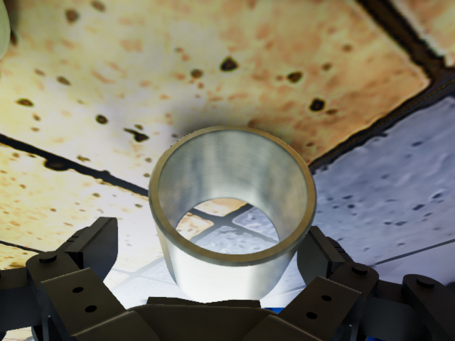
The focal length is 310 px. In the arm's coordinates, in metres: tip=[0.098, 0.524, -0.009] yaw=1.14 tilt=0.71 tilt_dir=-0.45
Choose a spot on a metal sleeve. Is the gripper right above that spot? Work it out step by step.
Metal sleeve: pixel (194, 172)
Spot straight below the gripper: (213, 176)
Gap right in the picture ≈ -0.010 m
Gap up in the picture ≈ 0.010 m
Picture right, in the arm's axes = (cos(yaw), sin(yaw)) = (cos(1.14), sin(1.14)) = (0.418, 0.909)
Picture up, in the arm's axes = (-sin(yaw), cos(yaw)) = (-0.909, 0.418)
Move = gap right · picture right + gap up · picture up = -0.010 · (0.418, 0.909) + 0.010 · (-0.909, 0.418) = (-0.013, -0.005) m
New position = tip + move = (0.098, 0.524) + (-0.013, -0.005) = (0.085, 0.519) m
Length of the move = √((-0.013)² + (-0.005)²) = 0.014 m
Lined up (within 0.02 m)? 0.014 < 0.02, so yes
